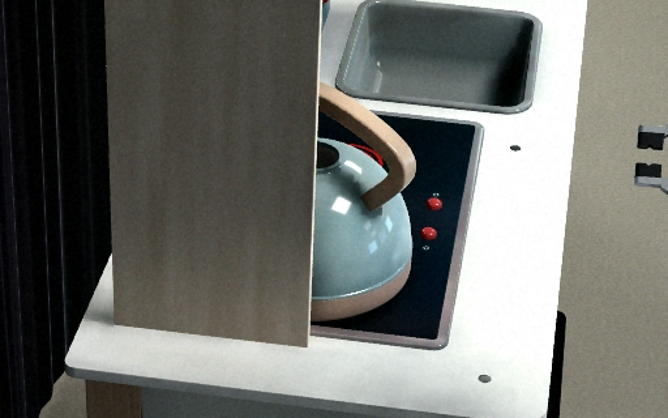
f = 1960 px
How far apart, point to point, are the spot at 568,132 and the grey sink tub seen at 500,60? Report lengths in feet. 0.6
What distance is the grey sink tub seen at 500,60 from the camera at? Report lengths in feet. 5.2
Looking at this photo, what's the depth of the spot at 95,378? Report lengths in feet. 3.9
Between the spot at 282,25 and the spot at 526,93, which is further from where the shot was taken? spot at 526,93
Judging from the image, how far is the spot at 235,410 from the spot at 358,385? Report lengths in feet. 0.3
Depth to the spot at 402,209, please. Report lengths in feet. 4.1
